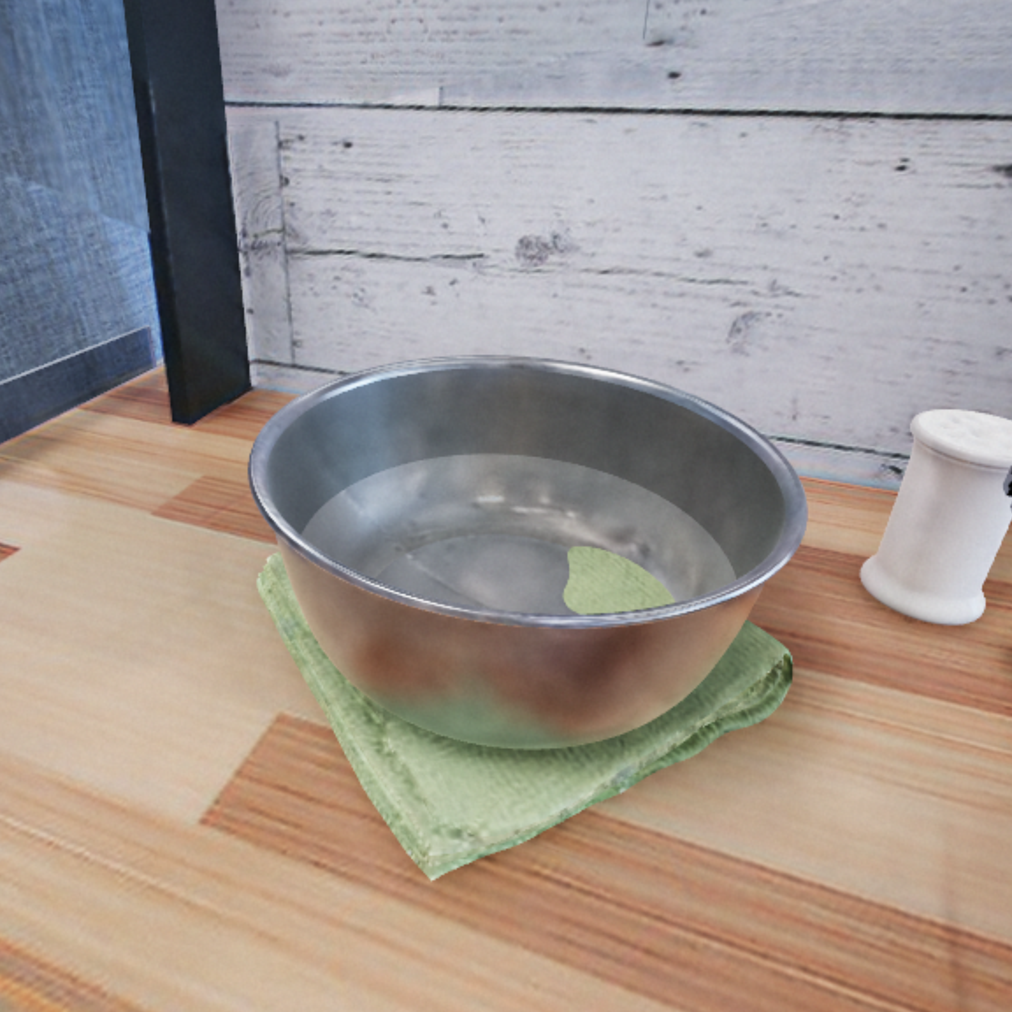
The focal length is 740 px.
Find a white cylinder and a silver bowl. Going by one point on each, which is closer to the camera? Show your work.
White cylinder: pixel (968, 517), depth ≈ 18.7 cm
Silver bowl: pixel (369, 485), depth ≈ 21.7 cm
Depths: 18.7 < 21.7
Closer: white cylinder
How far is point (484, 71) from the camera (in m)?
0.26
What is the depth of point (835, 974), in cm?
12.3
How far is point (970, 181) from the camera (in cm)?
21.9
